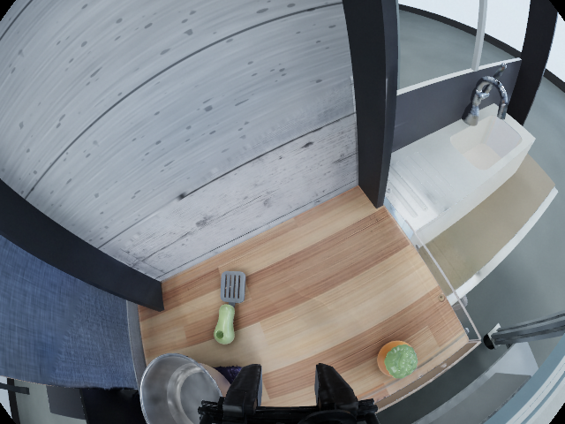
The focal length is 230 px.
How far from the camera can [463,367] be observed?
18.35 inches

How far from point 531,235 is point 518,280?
0.222 m

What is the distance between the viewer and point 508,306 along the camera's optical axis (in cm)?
49.7

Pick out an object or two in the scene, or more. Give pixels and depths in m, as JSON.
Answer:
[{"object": "toy", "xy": [394, 359], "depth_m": 0.158}, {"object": "spatula", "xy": [221, 331], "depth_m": 0.241}]

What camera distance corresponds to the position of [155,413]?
0.168 m

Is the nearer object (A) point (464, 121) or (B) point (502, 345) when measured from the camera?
(A) point (464, 121)

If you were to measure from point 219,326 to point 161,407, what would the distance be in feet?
0.440

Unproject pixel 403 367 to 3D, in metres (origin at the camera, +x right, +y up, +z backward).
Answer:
(0.102, -0.132, -0.150)

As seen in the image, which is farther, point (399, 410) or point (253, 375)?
point (399, 410)

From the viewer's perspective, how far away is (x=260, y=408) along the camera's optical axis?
0.098 metres

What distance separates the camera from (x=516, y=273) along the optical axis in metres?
0.538

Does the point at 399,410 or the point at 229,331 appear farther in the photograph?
the point at 399,410

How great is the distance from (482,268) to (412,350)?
0.224 m

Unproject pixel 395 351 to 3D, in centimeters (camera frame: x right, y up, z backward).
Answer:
(9.7, -12.0, -16.2)

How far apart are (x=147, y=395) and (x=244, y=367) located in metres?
0.170

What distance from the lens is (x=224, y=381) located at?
0.189 metres

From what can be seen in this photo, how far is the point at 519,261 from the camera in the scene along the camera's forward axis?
55.1 cm

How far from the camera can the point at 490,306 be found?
0.530 meters
